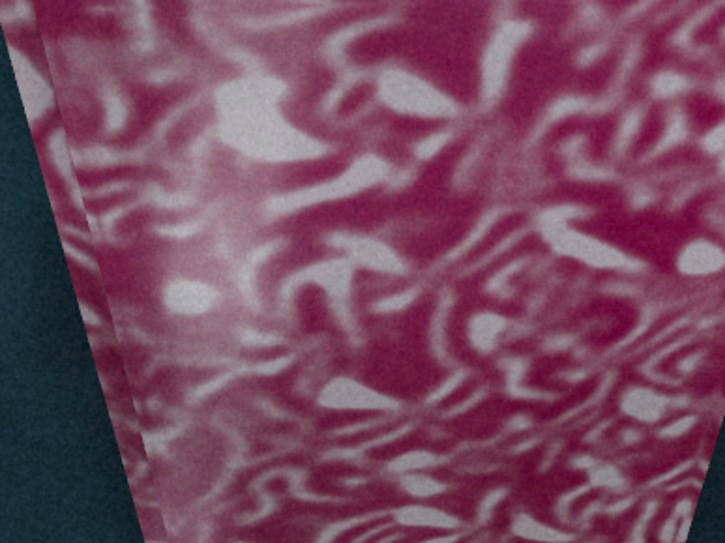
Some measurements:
Point (325, 448) sits 12 centimetres from the camera.
The depth at the playing card at (446, 362) is 11 centimetres.
In this image, the depth of point (454, 510) is roughly 12 centimetres.
